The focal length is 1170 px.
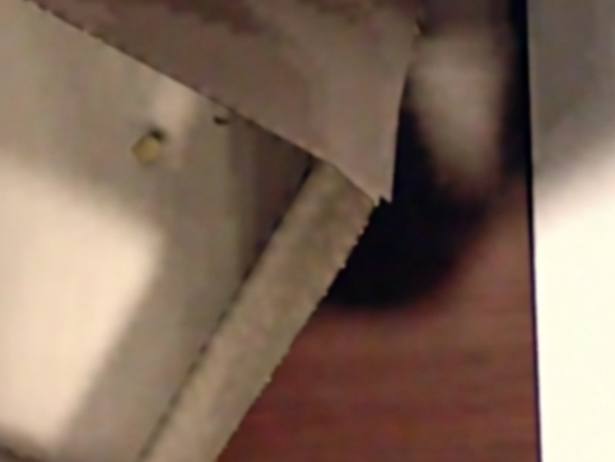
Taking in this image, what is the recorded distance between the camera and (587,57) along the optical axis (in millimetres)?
147

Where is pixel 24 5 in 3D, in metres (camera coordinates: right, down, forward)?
(-0.035, -0.028, 0.152)

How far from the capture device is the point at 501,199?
16.3 cm

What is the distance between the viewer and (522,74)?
0.493 feet

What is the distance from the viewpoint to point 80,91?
0.157 m

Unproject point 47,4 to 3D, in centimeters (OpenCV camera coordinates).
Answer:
(-2.1, -1.9, 10.1)

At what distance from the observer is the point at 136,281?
0.174m

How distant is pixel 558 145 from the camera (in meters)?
0.154

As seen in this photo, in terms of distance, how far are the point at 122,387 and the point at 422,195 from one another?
0.191ft

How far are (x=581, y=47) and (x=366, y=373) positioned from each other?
0.063 meters

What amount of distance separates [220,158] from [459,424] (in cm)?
6.0

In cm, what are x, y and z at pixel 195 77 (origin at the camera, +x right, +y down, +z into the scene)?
(-1.0, -1.3, 10.4)

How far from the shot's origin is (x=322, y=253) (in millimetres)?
123

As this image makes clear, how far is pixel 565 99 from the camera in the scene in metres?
0.150

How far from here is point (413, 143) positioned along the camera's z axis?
0.522 ft
